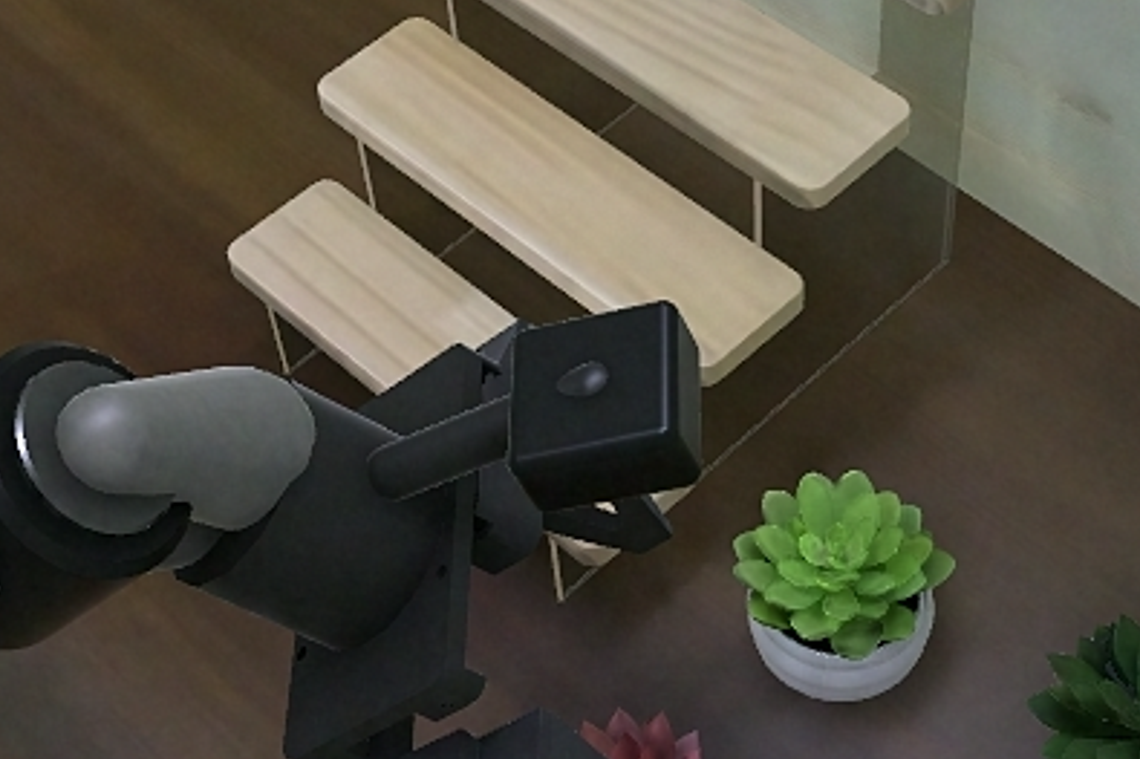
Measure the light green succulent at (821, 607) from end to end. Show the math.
Physical size ≈ 7.4 cm
Edges: (777, 677), (893, 494)
Size in the image = √((893 − 777)² + (677 − 494)²) = 217 px
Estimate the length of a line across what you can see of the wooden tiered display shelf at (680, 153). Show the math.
Physical size ≈ 20.6 cm
Edges: (450, 29), (926, 285)
Size in the image = √((926 − 450)² + (285 − 29)²) = 540 px
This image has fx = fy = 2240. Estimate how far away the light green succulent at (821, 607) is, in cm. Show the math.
Depth = focal length × physical size / size in the image = 2240 × 7.4 / 217 = 76.4 cm
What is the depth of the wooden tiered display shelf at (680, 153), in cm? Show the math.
Depth = focal length × physical size / size in the image = 2240 × 20.6 / 540 = 85.5 cm
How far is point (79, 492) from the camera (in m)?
0.484
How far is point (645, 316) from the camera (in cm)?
52.5
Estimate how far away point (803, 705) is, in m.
0.762
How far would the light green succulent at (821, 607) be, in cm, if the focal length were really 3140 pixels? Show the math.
Depth = focal length × physical size / size in the image = 3140 × 7.4 / 217 = 107.1 cm
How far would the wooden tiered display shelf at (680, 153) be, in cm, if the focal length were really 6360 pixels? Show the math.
Depth = focal length × physical size / size in the image = 6360 × 20.6 / 540 = 242.6 cm
